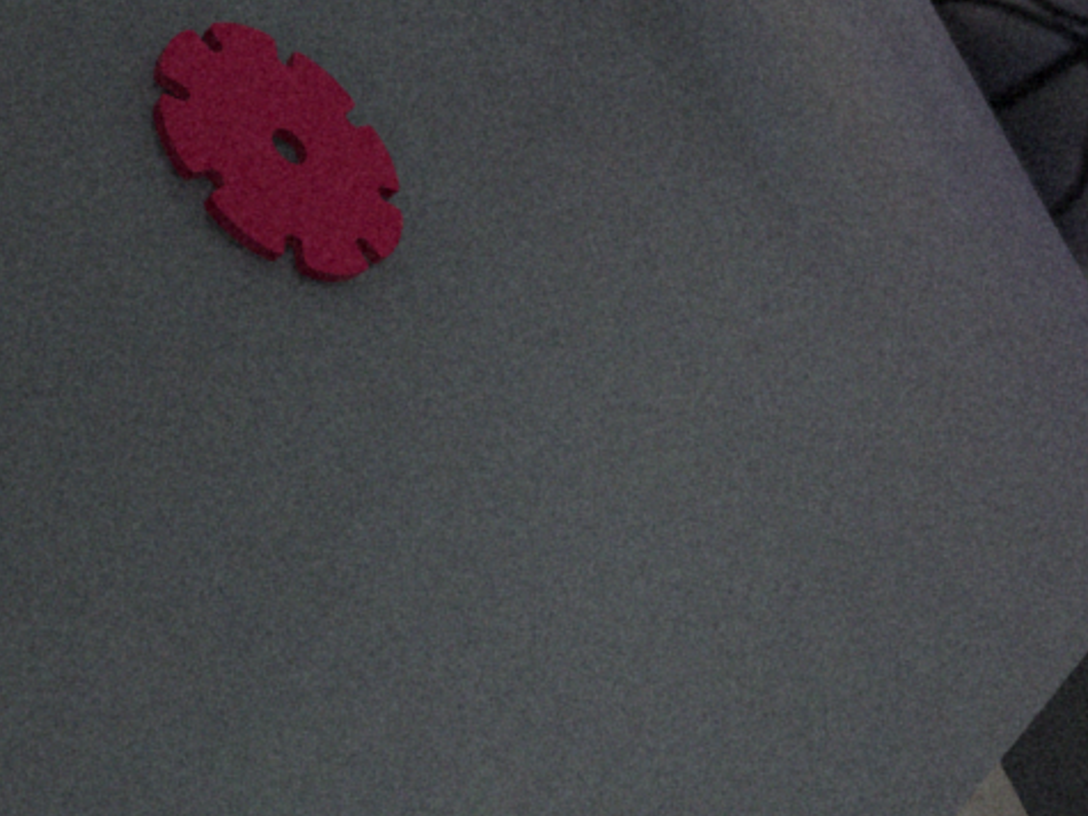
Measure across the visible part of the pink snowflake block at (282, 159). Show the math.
Real span ≈ 3.3 cm
Endpoints: (185, 32), (366, 268)
Span in pixels = √((366 - 185)² + (268 - 32)²) = 297 px
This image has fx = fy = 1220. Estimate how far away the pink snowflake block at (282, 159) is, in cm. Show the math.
Distance = focal length × real span / span in pixels = 1220 × 3.3 / 297 = 13.6 cm
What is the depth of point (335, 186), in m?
0.142
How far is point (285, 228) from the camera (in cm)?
13.2
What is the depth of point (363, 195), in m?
0.144
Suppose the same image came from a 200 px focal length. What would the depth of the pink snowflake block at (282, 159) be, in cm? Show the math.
Distance = focal length × real span / span in pixels = 200 × 3.3 / 297 = 2.2 cm
